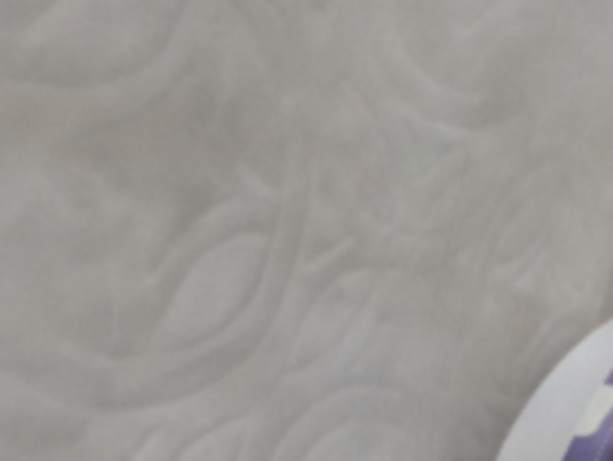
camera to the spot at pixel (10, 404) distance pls 105 millimeters
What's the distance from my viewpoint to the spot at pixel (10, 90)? 101 millimeters
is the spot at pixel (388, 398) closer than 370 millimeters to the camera Yes
